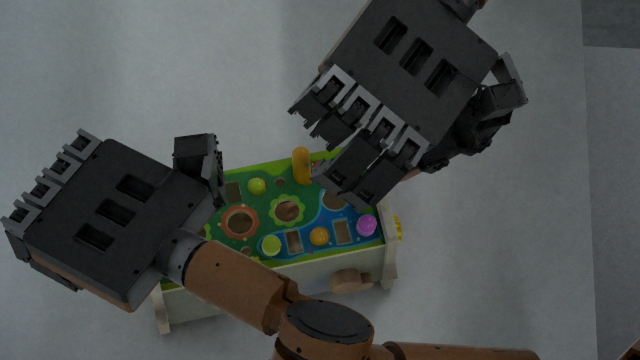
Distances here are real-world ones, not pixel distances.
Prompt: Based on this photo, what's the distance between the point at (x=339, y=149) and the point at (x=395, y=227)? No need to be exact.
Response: Straight line: 0.1 m.

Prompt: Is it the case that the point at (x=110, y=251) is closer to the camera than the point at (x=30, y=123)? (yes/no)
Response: Yes

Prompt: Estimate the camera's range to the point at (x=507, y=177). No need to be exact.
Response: 1.8 m.

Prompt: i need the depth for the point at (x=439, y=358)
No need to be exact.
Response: Looks like 1.4 m.

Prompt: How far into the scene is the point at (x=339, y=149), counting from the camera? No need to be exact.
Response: It's about 1.7 m away.

